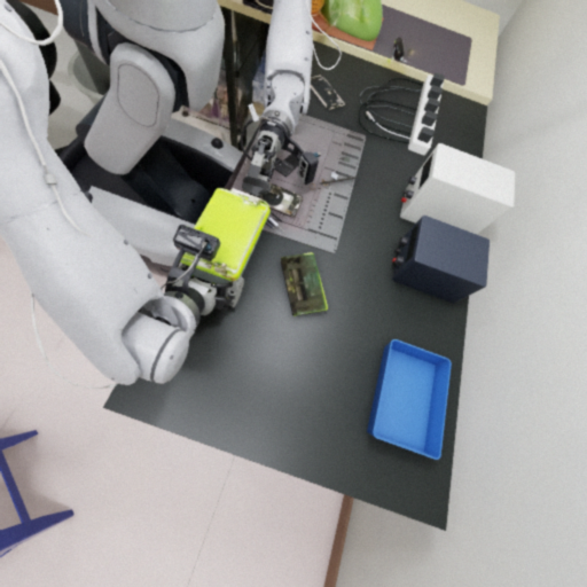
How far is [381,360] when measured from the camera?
63.5 centimetres

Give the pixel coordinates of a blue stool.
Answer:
[24, 529]

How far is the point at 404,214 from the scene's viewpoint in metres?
0.767

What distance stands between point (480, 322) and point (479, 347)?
0.221 feet

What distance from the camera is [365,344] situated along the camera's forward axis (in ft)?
2.108

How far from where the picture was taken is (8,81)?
0.232m

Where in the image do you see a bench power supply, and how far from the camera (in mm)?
(454, 188), 652 mm

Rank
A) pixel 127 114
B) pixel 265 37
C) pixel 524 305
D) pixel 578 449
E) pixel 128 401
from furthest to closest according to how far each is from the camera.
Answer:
pixel 265 37, pixel 127 114, pixel 524 305, pixel 128 401, pixel 578 449

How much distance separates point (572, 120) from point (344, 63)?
0.662 m

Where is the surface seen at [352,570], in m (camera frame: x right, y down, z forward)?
(0.179, 0.841, 0.911)

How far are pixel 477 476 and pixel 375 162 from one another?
78.1 centimetres

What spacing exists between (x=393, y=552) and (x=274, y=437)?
1.710 feet

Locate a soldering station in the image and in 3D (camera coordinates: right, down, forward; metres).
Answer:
(429,261), at (0.279, -0.065, 0.616)

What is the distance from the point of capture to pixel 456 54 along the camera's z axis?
1062 millimetres

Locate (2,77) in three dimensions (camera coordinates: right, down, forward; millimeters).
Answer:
(-224, -167, 231)

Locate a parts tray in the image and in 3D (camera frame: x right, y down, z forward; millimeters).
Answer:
(411,414), at (235, 242, 599)

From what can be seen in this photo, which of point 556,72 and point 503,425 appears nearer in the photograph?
point 503,425

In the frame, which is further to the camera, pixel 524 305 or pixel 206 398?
pixel 524 305

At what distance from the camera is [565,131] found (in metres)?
0.695

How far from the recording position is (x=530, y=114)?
0.861m

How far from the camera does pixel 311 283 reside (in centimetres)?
66.0
